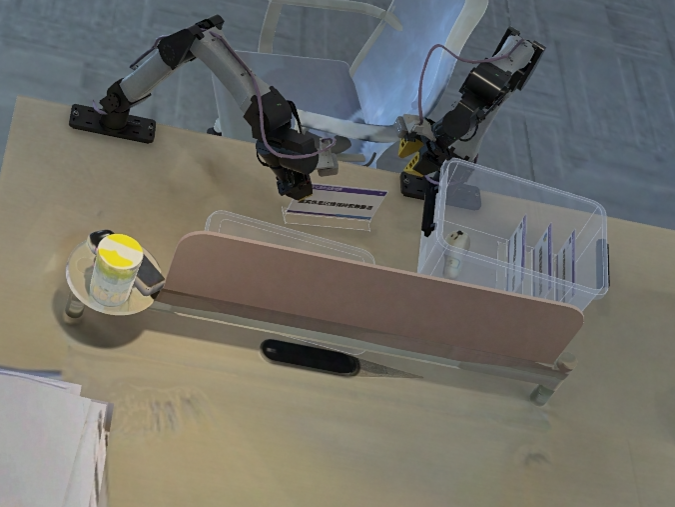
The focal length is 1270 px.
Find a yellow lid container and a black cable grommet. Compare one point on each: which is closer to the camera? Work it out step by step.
Yellow lid container: pixel (105, 283), depth ≈ 236.9 cm
Black cable grommet: pixel (342, 364), depth ≈ 266.2 cm
Compare the depths: 236.9 < 266.2
Closer to the camera: yellow lid container
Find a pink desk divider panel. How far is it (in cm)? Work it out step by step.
Pixel: (416, 295)
Edge pixels: (172, 257), (575, 335)
Size in pixels = √((575 − 172)² + (335 − 257)²) = 410 px
Real size ≈ 82.0 cm
Distance from the camera = focal length × real size / size in pixels = 1270 × 82.0 / 410 = 254.0 cm
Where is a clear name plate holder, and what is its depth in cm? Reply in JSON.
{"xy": [512, 247], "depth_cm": 293.8}
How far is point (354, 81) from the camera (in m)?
3.729
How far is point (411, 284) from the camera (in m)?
2.449
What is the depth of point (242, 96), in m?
2.539
